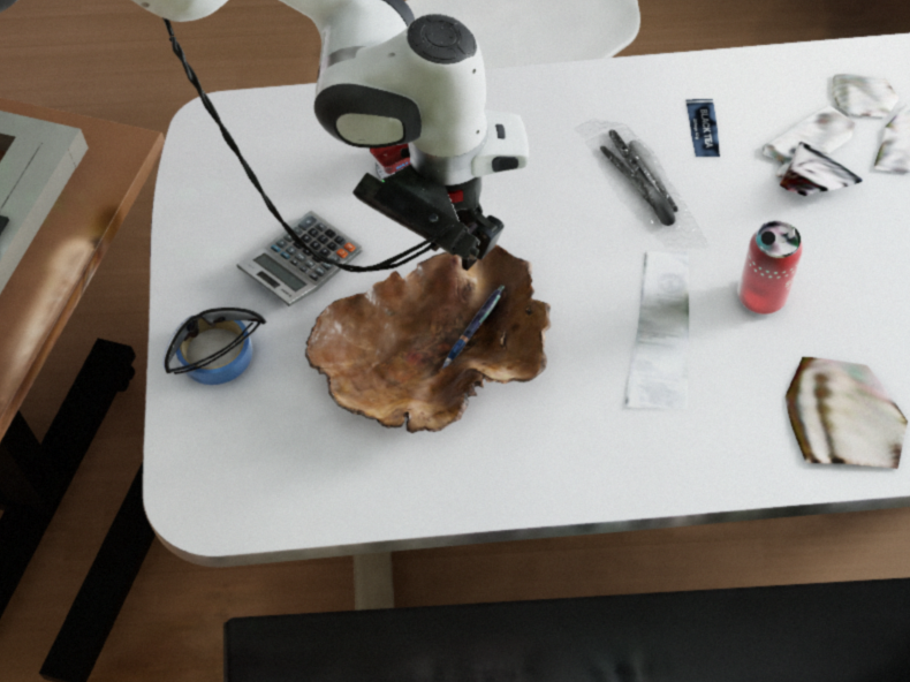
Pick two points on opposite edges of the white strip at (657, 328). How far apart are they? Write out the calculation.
True size ~ 6.7 cm
Endpoints: (637, 328), (688, 330)
Size in pixels = sqrt((688 - 637)**2 + (330 - 328)**2) = 51 px
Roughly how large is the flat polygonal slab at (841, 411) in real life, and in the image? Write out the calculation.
True size ~ 14.4 cm
Endpoints: (786, 408), (904, 416)
Size in pixels = sqrt((904 - 786)**2 + (416 - 408)**2) = 118 px
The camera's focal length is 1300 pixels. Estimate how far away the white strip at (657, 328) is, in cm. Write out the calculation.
Distance = focal length * true size / size in pixels = 1300 * 6.7 / 51 = 170.8 cm
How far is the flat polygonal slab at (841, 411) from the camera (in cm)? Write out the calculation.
Distance = focal length * true size / size in pixels = 1300 * 14.4 / 118 = 158.6 cm
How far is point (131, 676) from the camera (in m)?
2.232
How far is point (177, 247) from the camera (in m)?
1.760
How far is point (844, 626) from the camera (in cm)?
170.7
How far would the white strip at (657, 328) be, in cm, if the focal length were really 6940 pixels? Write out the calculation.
Distance = focal length * true size / size in pixels = 6940 * 6.7 / 51 = 911.7 cm
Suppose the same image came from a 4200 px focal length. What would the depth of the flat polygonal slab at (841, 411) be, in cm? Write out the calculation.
Distance = focal length * true size / size in pixels = 4200 * 14.4 / 118 = 512.5 cm
